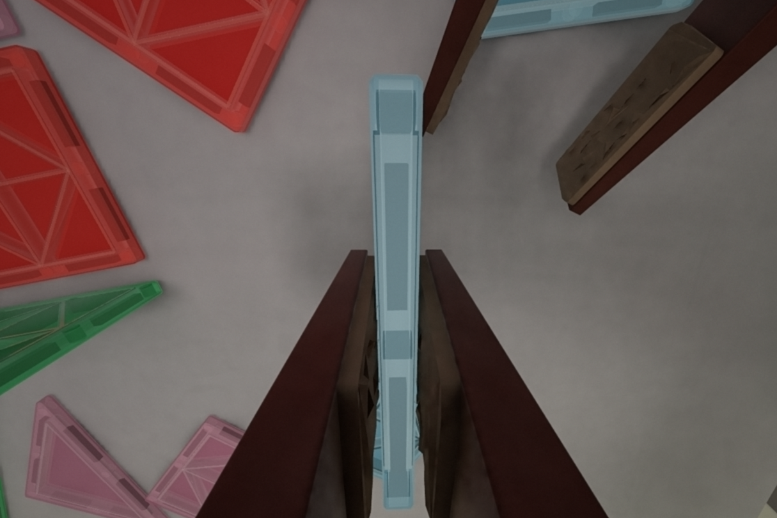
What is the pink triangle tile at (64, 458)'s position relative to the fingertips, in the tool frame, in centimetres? 17.5 cm left, then 12.1 cm down, then 6.4 cm forward
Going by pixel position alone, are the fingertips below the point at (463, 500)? no
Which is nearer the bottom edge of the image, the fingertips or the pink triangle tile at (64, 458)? the pink triangle tile at (64, 458)
